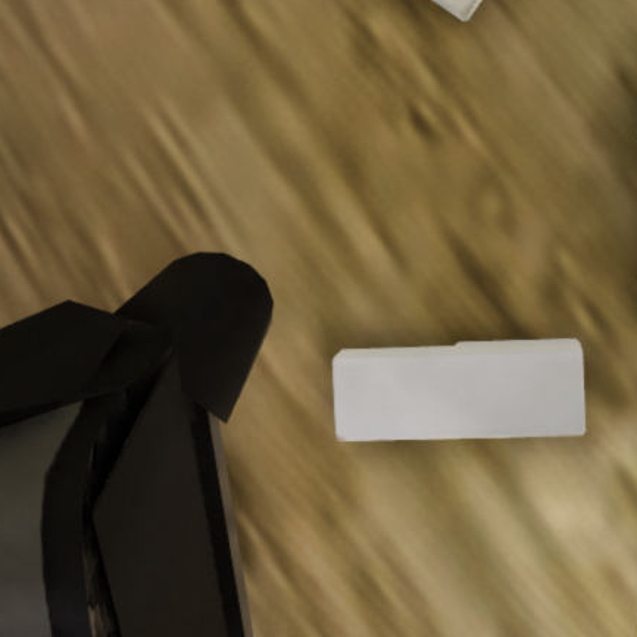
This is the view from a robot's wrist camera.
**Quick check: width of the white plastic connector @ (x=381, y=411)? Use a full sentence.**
The breadth of the white plastic connector @ (x=381, y=411) is about 1.1cm.

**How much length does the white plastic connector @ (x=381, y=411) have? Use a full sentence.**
In real life, the white plastic connector @ (x=381, y=411) is about 2.6cm long.

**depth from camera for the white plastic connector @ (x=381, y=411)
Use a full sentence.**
Looking through the camera, the white plastic connector @ (x=381, y=411) is about 13.6cm away.

